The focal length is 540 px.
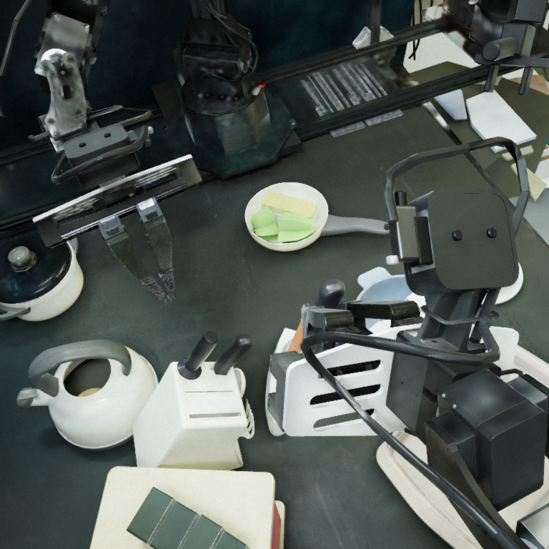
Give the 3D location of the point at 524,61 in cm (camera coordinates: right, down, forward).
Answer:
(34.3, -29.2, 74.6)

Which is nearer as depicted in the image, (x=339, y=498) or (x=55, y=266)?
(x=339, y=498)

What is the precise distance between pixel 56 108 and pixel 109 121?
51.2cm

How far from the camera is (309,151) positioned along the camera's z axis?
87.4 cm

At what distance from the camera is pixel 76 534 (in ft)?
1.837

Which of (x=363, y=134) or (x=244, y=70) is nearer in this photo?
(x=244, y=70)

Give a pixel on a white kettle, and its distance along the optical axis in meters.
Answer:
(94, 430), 0.580 meters

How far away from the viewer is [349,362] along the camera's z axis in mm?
282

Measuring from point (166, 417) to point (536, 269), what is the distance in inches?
19.55

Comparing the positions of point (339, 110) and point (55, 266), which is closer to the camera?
point (55, 266)

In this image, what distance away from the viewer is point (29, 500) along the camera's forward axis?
585 mm

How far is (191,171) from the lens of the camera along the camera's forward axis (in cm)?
50.3

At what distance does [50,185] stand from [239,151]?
319 millimetres

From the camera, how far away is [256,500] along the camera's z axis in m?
0.457

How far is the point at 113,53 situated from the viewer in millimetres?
914

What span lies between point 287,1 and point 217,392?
73.5 centimetres

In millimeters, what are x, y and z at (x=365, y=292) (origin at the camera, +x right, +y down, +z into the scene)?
(107, 21, 638)

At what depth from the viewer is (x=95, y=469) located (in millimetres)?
599
